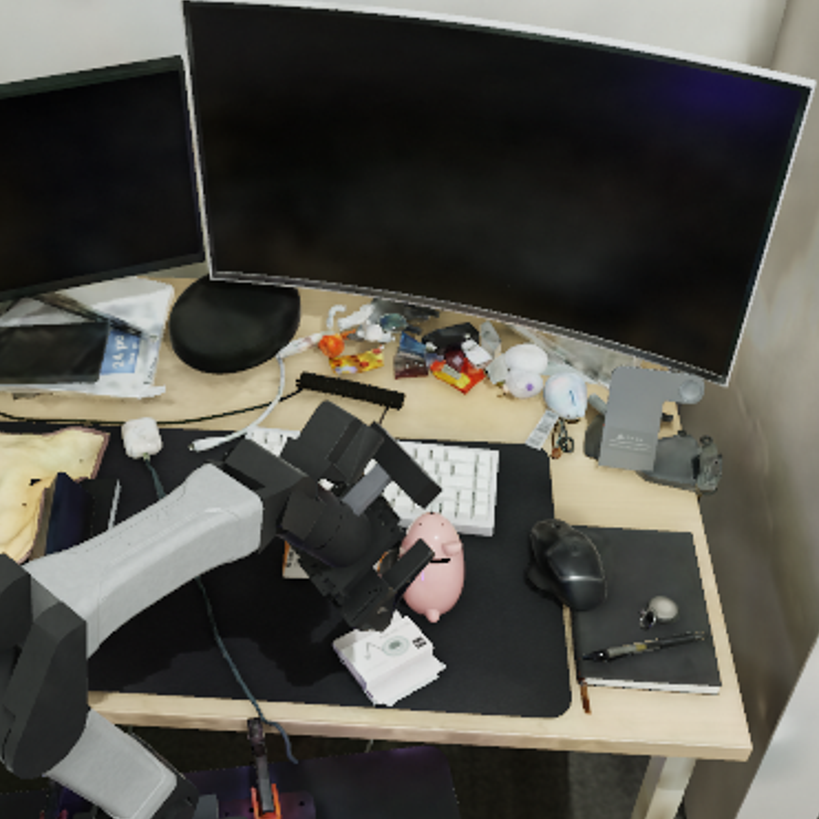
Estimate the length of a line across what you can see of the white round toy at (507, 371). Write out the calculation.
Actual size ≈ 7.7 cm
Endpoints: (485, 371), (542, 371)
Size in the image = 542 − 485 = 57 px
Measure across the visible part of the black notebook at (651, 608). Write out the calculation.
Actual size ≈ 15.8 cm
Endpoints: (570, 622), (706, 600)
Size in the image = √((706 − 570)² + (622 − 600)²) = 138 px
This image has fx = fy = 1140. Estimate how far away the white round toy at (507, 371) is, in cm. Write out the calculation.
Distance = focal length × actual size ÷ size in the image = 1140 × 7.7 ÷ 57 = 154.0 cm
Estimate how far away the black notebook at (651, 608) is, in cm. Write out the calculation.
Distance = focal length × actual size ÷ size in the image = 1140 × 15.8 ÷ 138 = 130.5 cm
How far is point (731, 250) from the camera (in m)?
1.320
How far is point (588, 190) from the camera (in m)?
1.361
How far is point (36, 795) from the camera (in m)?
1.171
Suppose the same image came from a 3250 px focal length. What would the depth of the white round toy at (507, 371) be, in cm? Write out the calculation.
Distance = focal length × actual size ÷ size in the image = 3250 × 7.7 ÷ 57 = 439.0 cm
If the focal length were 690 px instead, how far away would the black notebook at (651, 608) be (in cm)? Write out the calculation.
Distance = focal length × actual size ÷ size in the image = 690 × 15.8 ÷ 138 = 79.0 cm
